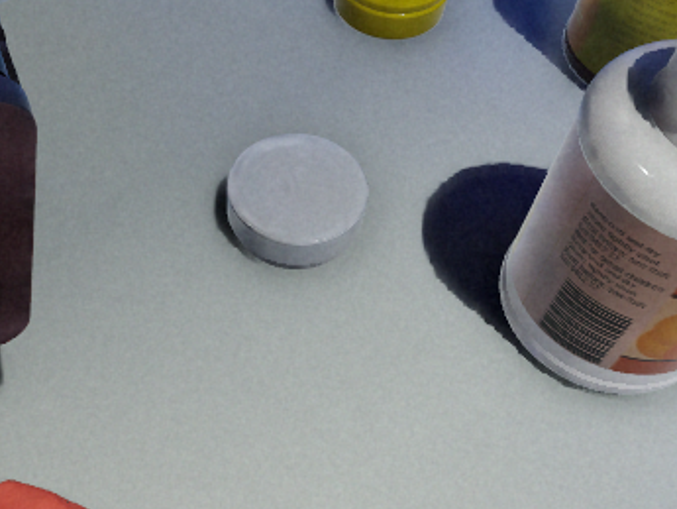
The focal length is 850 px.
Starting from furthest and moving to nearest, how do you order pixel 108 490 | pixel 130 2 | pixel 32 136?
pixel 130 2, pixel 108 490, pixel 32 136

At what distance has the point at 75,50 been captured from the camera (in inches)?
11.02

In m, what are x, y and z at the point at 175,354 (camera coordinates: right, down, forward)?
(-0.043, 0.026, 0.222)

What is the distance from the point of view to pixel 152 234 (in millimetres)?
242

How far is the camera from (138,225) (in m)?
0.243

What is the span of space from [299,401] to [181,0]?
158 millimetres

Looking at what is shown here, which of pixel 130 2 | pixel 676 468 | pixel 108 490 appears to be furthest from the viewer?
pixel 130 2

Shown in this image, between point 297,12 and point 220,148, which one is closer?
point 220,148

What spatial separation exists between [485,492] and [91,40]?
191 millimetres

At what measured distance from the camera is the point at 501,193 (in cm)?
26.4

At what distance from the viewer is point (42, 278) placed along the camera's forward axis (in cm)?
23.0

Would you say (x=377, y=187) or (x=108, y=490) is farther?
(x=377, y=187)

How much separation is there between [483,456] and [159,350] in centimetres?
8.6

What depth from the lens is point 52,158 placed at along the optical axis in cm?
25.3

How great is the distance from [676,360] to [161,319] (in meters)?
0.128

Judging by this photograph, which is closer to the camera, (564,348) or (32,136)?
(32,136)

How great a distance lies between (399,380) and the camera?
0.225 metres

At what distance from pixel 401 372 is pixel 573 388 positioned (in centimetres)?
4.5

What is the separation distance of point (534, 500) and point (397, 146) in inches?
4.46

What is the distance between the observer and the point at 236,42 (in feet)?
0.949

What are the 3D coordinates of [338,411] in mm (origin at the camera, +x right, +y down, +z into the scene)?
(0, 40, 218)

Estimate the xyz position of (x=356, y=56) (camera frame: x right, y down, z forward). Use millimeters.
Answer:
(6, -68, 291)

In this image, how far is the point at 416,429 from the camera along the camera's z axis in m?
0.218
